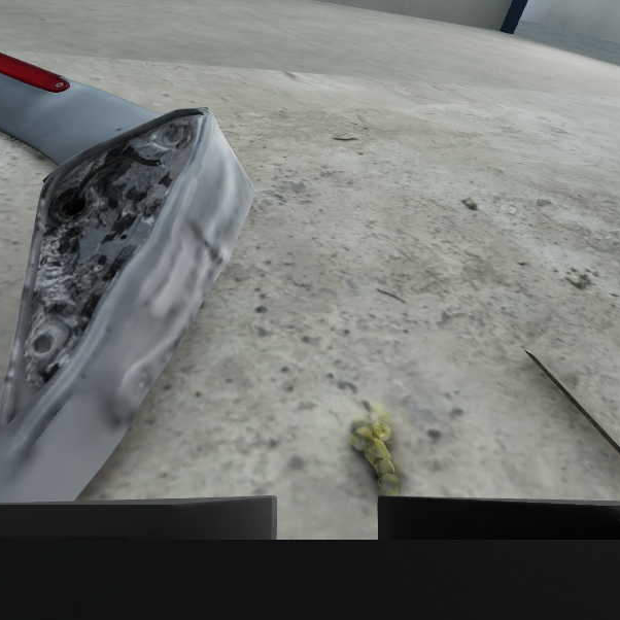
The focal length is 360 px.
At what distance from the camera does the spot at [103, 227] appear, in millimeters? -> About 220 millimeters from the camera.
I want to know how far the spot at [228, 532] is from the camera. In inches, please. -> 1.7 inches.
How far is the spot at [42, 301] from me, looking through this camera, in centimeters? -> It's about 20.1 centimeters away.
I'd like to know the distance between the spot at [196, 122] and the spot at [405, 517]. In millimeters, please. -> Straight line: 254 millimeters.
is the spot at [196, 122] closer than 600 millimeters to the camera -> yes
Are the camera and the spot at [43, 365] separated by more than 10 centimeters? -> yes
